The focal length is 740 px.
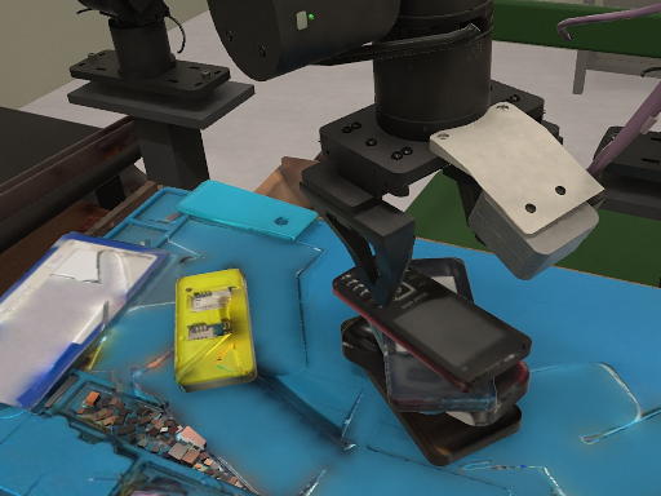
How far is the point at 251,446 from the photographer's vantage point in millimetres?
460

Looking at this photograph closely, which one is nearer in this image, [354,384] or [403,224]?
[403,224]

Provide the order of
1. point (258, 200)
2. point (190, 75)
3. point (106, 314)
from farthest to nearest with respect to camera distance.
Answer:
point (190, 75) → point (258, 200) → point (106, 314)

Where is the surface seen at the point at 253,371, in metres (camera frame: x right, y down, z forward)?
(-0.052, 0.084, 0.502)

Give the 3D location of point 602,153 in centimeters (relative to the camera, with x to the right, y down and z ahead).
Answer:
(12.2, -4.3, 33.2)

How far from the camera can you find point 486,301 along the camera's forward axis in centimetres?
55.6

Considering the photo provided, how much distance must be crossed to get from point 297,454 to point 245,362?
80 mm

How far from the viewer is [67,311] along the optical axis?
569 millimetres

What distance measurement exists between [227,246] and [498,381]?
28.5cm

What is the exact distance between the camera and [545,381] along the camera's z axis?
1.594 feet

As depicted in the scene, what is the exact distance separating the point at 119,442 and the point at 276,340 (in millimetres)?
131

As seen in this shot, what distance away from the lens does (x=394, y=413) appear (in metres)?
0.47

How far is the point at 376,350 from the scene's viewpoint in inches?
18.75

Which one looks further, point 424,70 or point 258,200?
point 258,200

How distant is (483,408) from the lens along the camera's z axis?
1.344 feet

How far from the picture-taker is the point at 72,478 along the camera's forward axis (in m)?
0.44

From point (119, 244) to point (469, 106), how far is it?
15.26 inches

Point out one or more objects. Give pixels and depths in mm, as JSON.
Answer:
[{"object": "black keypad phone", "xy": [462, 345], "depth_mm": 429}, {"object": "yellow phone", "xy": [218, 332], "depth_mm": 537}, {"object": "cyan phone back cover", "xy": [261, 213], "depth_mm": 667}]
